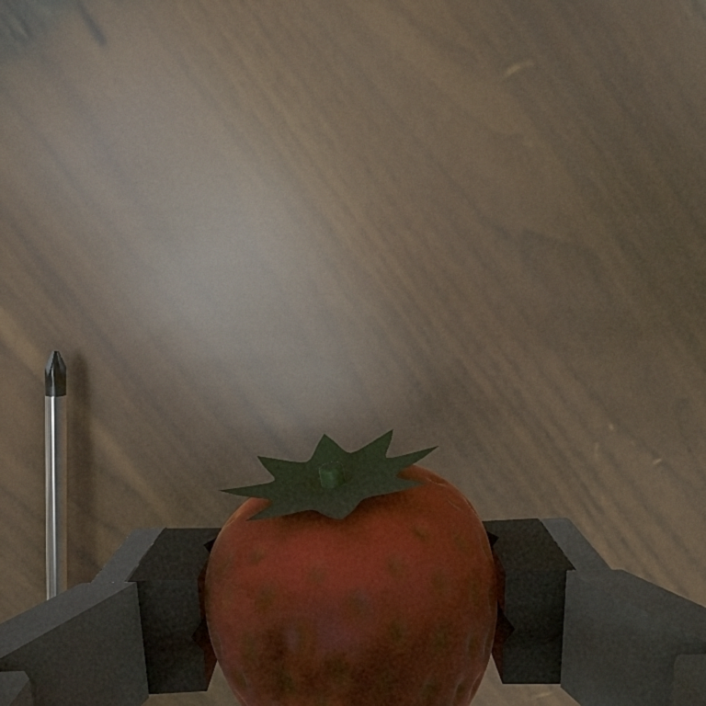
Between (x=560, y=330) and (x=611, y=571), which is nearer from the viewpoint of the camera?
(x=611, y=571)

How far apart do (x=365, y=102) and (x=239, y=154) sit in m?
0.042

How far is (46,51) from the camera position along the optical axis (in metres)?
0.158

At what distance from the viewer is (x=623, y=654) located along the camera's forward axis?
0.214 feet

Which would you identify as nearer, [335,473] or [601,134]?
[335,473]

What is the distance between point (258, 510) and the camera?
7.7 cm

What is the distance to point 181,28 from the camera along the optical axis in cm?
15.8

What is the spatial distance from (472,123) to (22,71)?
0.138 meters

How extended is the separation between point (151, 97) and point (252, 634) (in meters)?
0.157

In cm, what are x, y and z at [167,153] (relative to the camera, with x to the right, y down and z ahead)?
(-5.8, -6.2, 16.5)

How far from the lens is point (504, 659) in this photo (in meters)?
0.074

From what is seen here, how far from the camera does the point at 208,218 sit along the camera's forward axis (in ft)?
0.555

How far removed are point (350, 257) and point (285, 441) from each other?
6.7 centimetres

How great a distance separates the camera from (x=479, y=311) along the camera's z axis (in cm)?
17.8

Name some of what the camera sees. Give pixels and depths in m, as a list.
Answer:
- screwdriver [56,554]: 0.173 m

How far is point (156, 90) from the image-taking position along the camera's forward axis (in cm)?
16.2

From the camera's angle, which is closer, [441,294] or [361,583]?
[361,583]

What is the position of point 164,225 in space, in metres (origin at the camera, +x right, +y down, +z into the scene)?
(-0.060, -0.041, 0.169)
